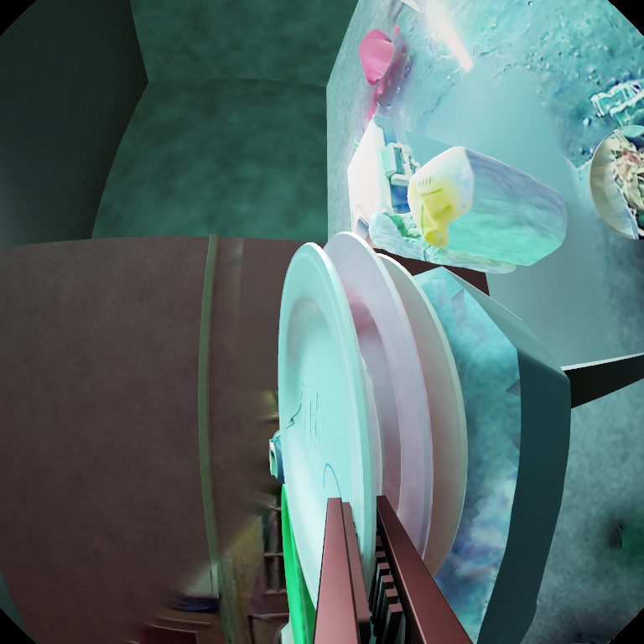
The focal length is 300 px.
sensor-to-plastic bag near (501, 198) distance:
20.1 inches
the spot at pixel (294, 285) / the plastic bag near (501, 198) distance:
22.3 inches
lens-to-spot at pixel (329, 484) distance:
6.0 inches
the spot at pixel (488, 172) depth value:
19.6 inches
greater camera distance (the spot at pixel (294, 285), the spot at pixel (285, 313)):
The spot at pixel (285, 313)
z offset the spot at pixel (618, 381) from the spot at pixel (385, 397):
3.8 inches
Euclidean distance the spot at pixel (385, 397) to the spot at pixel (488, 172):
23.0 inches
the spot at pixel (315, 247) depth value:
4.1 inches
